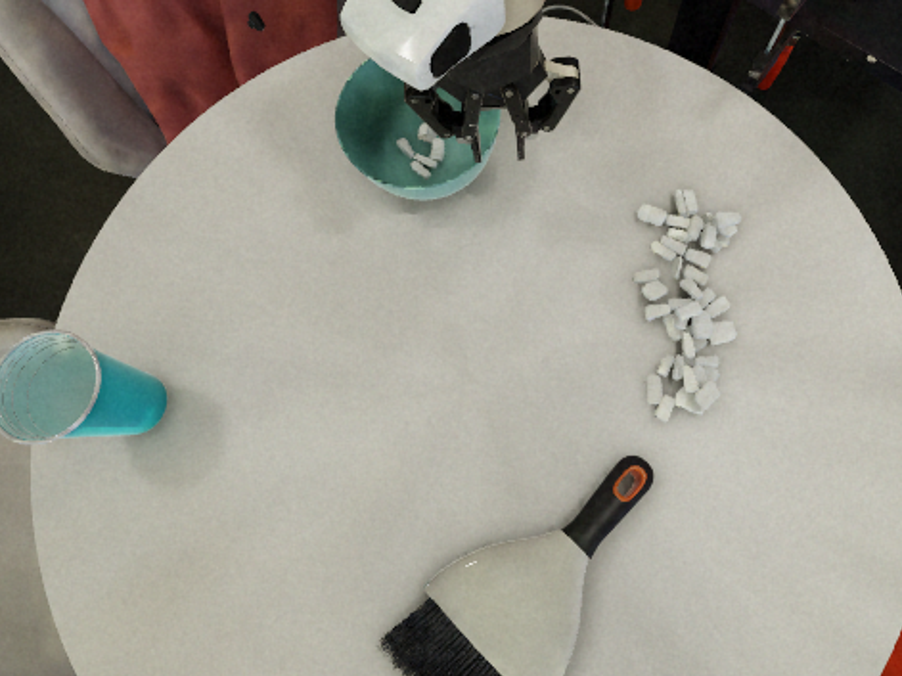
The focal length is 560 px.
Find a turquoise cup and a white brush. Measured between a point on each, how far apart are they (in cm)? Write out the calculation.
Turquoise cup: at (43, 387), depth ≈ 51.0 cm
White brush: at (493, 638), depth ≈ 49.4 cm
Gap in the image plane ≈ 46.3 cm
Depth gap = 51.0 − 49.4 = 1.6 cm
Straight-line distance = √(gap in the image plane² + depth gap²) = √(46.3² + 1.6²) = 46.3 cm
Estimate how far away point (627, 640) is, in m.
0.52
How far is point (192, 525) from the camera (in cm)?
55.2
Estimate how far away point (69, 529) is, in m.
0.55
